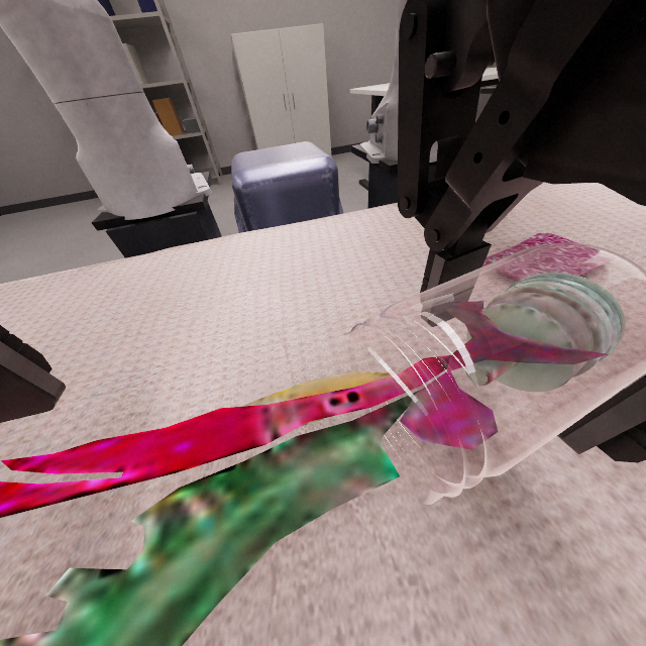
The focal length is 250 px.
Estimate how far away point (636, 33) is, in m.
0.041
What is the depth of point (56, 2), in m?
0.262
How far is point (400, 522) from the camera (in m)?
0.109
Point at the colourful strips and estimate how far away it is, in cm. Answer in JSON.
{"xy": [257, 496], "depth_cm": 6.1}
